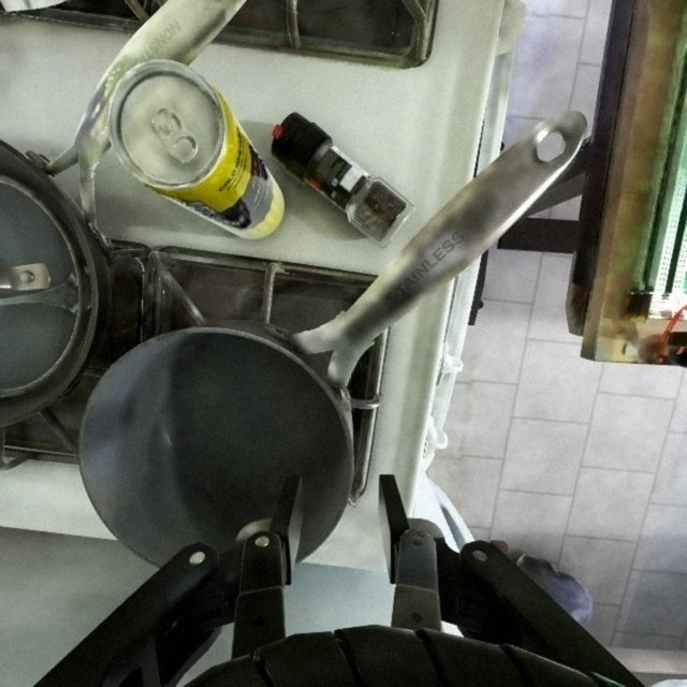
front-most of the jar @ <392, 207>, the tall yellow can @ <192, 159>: The tall yellow can
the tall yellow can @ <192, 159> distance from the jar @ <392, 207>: 14.6 centimeters
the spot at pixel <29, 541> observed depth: 35.4 centimeters
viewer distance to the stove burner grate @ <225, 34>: 26.6 centimeters
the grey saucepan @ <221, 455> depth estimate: 28.3 centimeters
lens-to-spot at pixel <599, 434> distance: 127.9 centimeters
